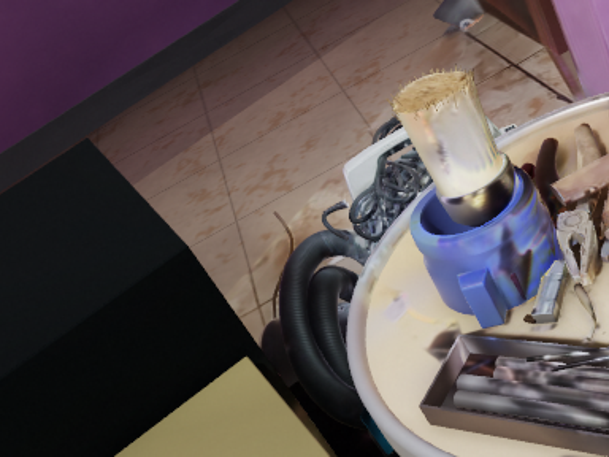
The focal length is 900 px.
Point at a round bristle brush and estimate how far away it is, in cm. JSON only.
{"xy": [441, 130], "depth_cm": 57.0}
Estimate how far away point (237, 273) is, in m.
2.006
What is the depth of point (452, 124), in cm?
56.9
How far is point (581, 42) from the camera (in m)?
1.635
